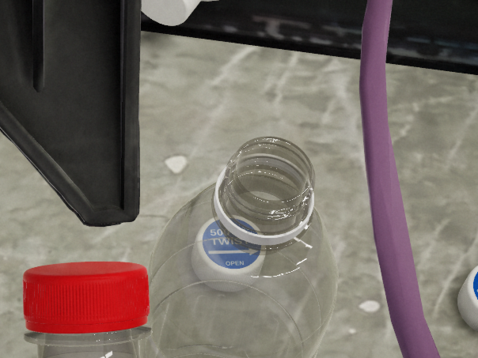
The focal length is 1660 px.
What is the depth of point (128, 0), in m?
0.363
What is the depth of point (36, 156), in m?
0.373
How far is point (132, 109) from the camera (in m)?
0.373
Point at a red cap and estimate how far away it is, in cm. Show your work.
Pixel: (128, 303)
Edge pixels: (22, 296), (148, 290)
Size in pixels = √((148 − 22)² + (296 − 290)²) = 126 px
True size ≈ 3.1 cm
Distance from the camera = focal length × true size ÷ size in pixels = 1660 × 3.1 ÷ 126 = 40.8 cm
